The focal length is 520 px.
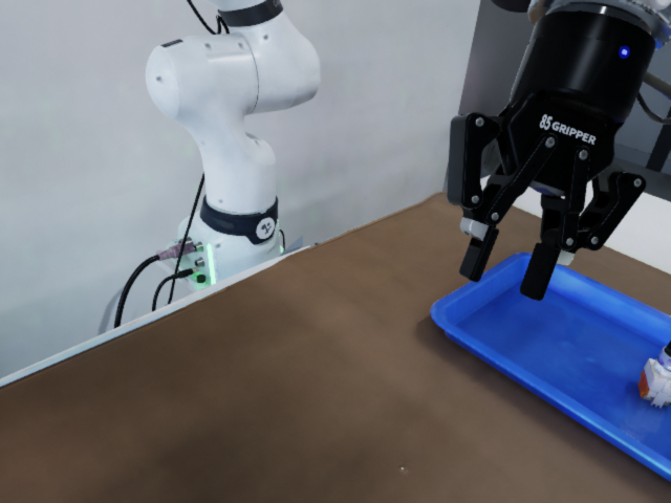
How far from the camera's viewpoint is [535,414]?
55.0 centimetres

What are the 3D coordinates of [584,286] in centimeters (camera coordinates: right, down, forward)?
(34.8, 4.9, 73.1)

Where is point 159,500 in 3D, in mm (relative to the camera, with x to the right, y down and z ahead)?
(-150, 213, 448)

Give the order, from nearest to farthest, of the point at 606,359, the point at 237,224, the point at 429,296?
the point at 606,359 → the point at 429,296 → the point at 237,224

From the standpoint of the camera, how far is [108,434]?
50.1 centimetres

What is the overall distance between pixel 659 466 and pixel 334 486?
0.959ft

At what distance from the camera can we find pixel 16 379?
551 mm

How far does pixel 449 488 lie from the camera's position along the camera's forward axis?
1.541 ft

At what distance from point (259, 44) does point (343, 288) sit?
0.35 metres

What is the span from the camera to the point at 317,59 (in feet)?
2.48

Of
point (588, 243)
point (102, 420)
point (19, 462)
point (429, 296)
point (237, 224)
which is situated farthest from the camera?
point (237, 224)

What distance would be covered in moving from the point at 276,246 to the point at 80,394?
413 mm

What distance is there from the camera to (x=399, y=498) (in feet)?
1.51

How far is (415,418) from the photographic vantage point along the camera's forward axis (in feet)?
1.75

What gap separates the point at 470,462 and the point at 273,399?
204 millimetres

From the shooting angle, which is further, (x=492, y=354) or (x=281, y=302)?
(x=281, y=302)

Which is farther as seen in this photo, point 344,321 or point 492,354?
point 344,321

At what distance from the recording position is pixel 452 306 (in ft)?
2.14

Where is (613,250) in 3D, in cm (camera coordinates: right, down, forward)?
(47.1, -0.1, 88.7)

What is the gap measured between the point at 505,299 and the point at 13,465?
596 mm

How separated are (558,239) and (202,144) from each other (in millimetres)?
533

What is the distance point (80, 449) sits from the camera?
19.08 inches
